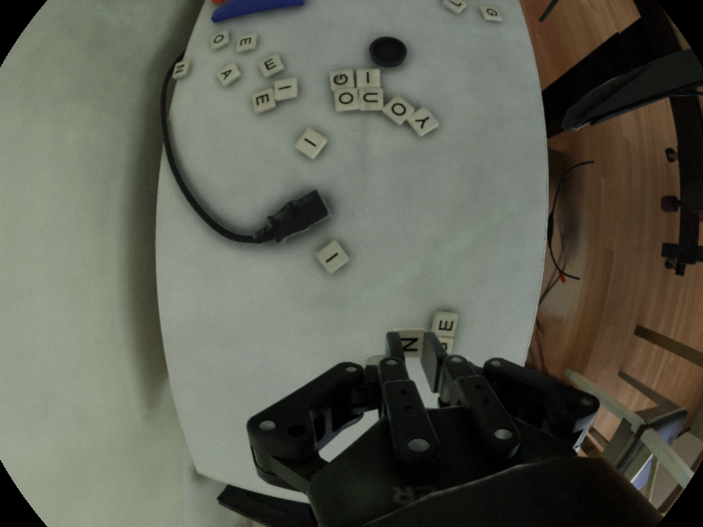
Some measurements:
Prompt: Need depth of the surface at (224,246) from the camera.
(a) 21.6 centimeters (b) 37.5 centimeters
Response: a

Prompt: Say which is more distant from the camera: the surface at (424,484) or the surface at (421,287).
(a) the surface at (421,287) (b) the surface at (424,484)
Response: a

Prompt: Checking: how far is the black disk at pixel (379,55) from my camera right now?
(a) 38.7 centimeters (b) 18.4 centimeters
Response: b

Prompt: Please tell me the depth of the black power cable at pixel (286,221) as seen from the camera.
(a) 19.2 centimeters (b) 11.2 centimeters
Response: a

